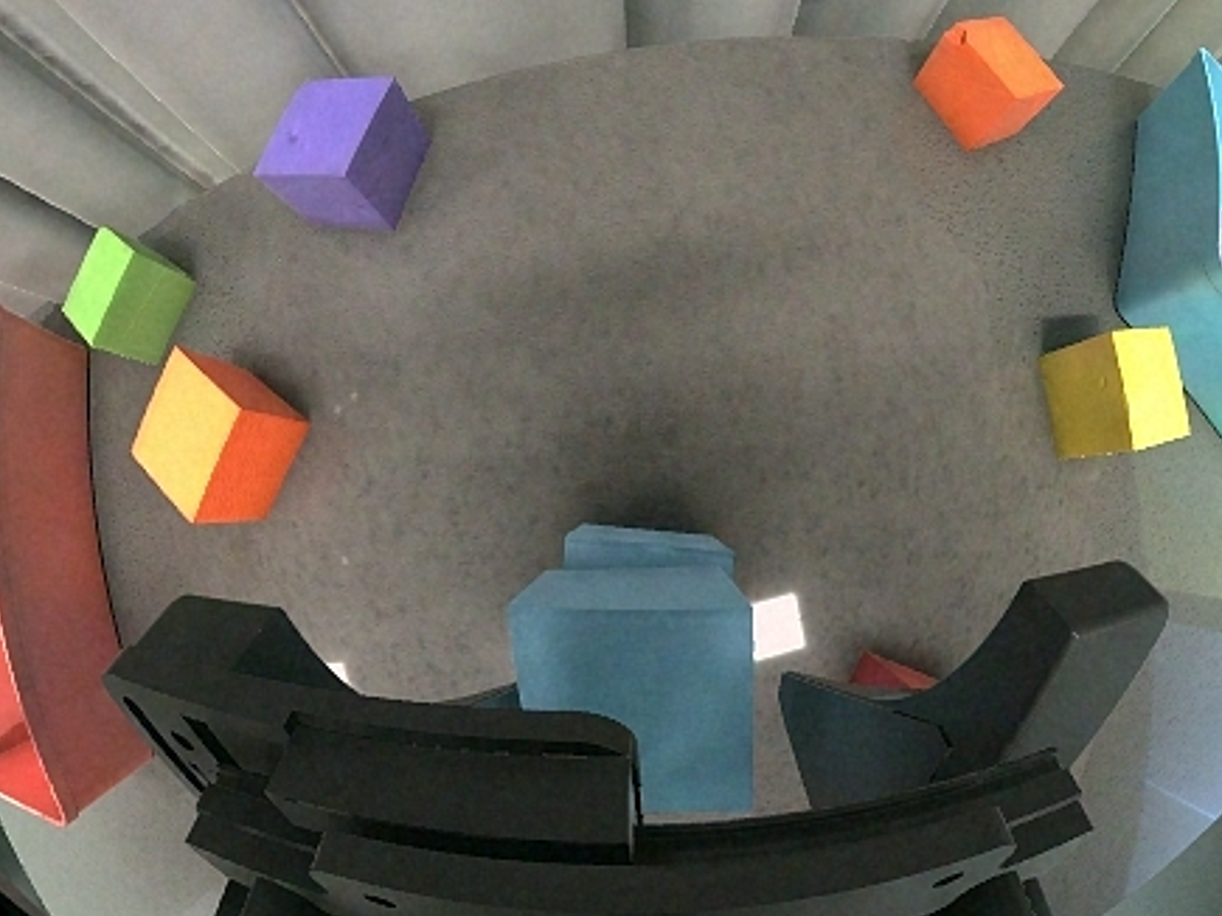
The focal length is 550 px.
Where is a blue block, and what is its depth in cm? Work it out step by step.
Position in the image: (591, 540)
Edges: (564, 545), (732, 554)
Size in pixels = √((732 − 564)² + (554 − 545)²) = 168 px
True size ≈ 5.8 cm
Distance from the camera = focal length × true size ÷ size in pixels = 550 × 5.8 ÷ 168 = 19.0 cm
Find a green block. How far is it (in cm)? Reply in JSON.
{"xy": [122, 276], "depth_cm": 19.6}
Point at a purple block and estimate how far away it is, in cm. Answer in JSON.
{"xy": [344, 144], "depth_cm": 20.0}
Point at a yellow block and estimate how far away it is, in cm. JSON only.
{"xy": [1133, 400], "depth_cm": 19.1}
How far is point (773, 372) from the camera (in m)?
0.254
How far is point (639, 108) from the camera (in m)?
0.266
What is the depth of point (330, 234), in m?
0.258
